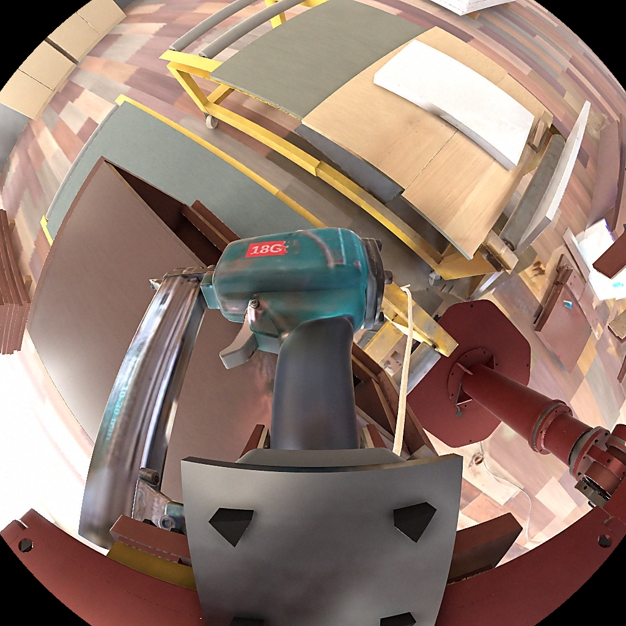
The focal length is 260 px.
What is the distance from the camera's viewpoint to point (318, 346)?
12.1 centimetres

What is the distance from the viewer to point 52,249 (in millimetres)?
258

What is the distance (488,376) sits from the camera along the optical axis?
736 millimetres

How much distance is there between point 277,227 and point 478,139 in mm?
550

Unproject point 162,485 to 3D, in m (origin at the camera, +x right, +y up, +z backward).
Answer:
(-0.201, -0.230, -0.260)

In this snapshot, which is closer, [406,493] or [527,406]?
[406,493]

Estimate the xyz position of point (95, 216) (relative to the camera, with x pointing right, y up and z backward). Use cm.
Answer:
(-28.4, 12.6, -24.5)

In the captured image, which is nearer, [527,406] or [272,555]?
[272,555]

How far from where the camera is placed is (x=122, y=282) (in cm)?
24.5

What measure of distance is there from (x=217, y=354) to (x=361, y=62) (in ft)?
2.739

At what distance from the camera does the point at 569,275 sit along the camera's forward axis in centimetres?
94.3

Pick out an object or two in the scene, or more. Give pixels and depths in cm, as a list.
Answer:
- teal pneumatic nail gun [293,278]: 14.7 cm
- cream air hose [404,375]: 31.4 cm
- light wood panel [405,149]: 50.1 cm
- white panel [423,84]: 44.8 cm

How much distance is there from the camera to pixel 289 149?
3.070 ft

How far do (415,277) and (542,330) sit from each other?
0.767m

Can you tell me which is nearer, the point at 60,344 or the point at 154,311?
the point at 154,311

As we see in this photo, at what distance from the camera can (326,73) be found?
0.515 m

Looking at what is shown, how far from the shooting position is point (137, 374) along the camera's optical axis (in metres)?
0.116

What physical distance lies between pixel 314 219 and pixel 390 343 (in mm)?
604
